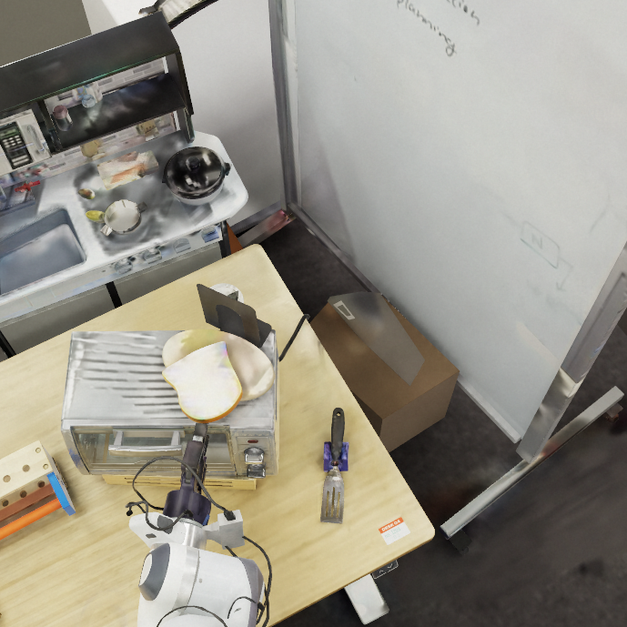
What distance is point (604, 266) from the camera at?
About 1.81 metres
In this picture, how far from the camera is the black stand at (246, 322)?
About 1.64 metres
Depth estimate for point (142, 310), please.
About 2.03 metres
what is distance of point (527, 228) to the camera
About 1.95 metres
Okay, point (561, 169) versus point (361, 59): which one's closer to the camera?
Point (561, 169)
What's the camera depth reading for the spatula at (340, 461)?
About 1.83 metres
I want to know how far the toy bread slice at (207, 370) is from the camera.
About 1.64 metres
